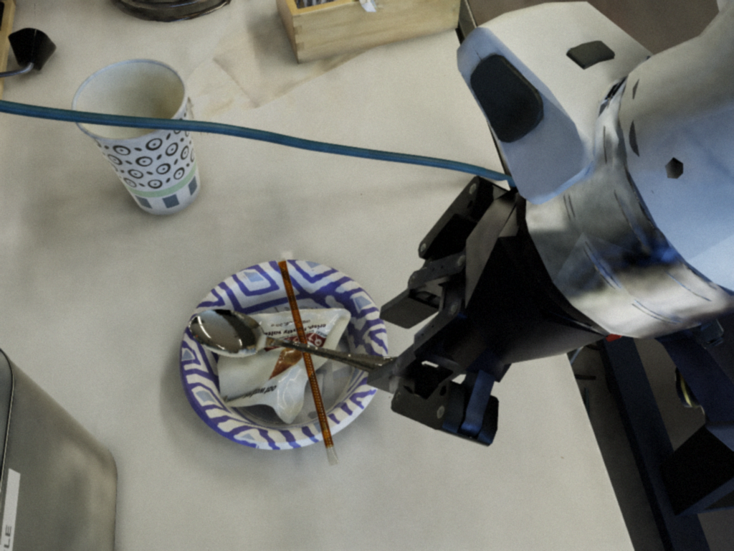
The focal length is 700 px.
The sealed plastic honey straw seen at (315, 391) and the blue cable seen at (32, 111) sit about 11 inches from each other.
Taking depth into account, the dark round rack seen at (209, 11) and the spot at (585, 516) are 24 inches apart.
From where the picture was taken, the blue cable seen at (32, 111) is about 19 inches away.
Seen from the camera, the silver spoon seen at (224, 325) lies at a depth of 21 inches.
